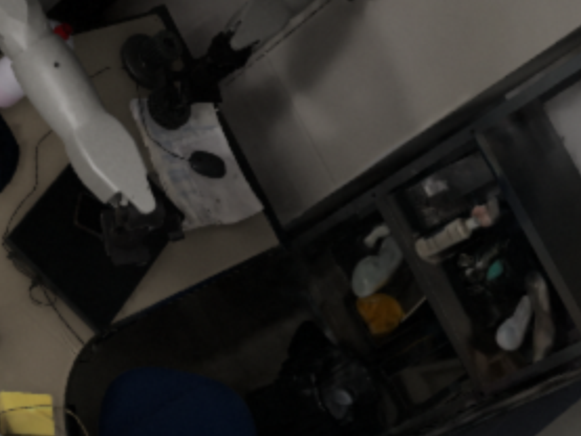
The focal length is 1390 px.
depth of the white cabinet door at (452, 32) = 327 centimetres
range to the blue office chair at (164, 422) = 292 centimetres
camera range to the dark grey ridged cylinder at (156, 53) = 293 centimetres
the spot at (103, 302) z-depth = 263 centimetres
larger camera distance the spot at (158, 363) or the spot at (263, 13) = The spot at (158, 363)
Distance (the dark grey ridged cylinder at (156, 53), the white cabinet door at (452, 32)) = 75 centimetres
